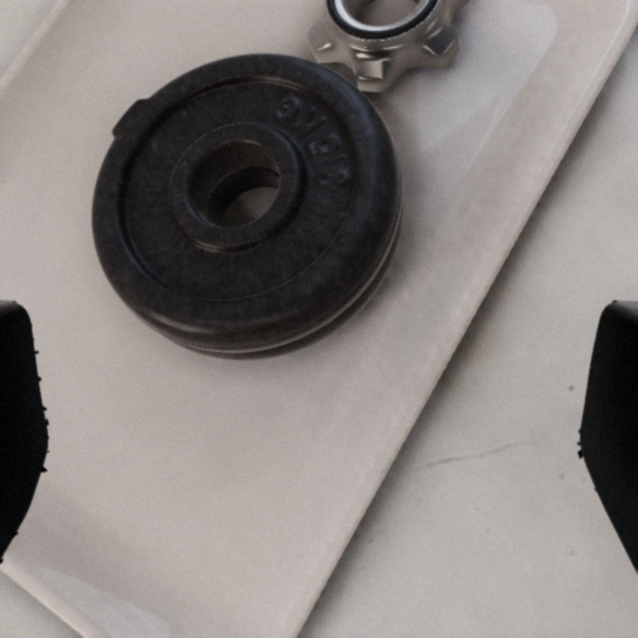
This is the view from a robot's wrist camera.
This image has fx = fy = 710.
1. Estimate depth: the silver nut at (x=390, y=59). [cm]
22.8 cm
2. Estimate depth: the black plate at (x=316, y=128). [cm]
20.5 cm
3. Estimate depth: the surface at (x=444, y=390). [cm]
20.8 cm
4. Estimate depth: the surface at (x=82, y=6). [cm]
27.0 cm
